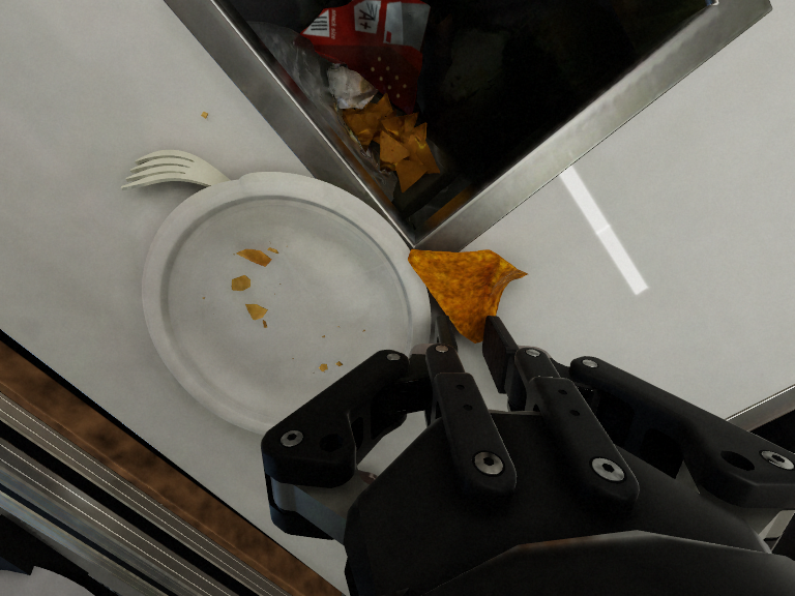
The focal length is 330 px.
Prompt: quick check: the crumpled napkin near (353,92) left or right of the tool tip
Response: left

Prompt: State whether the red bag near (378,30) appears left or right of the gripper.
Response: left

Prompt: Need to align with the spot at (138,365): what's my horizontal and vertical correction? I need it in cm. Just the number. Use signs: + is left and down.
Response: (19.3, 3.2)

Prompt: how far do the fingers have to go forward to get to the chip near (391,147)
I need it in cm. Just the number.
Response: 31.8

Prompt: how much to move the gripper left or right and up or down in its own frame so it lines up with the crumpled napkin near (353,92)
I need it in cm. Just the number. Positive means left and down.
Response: (10.0, -17.4)

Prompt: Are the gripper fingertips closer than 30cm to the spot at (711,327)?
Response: yep

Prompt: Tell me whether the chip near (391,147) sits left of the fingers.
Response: yep

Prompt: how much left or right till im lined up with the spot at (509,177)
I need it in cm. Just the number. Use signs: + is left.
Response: -1.7

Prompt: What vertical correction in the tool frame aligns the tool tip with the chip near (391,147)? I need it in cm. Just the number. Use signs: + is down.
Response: -11.4

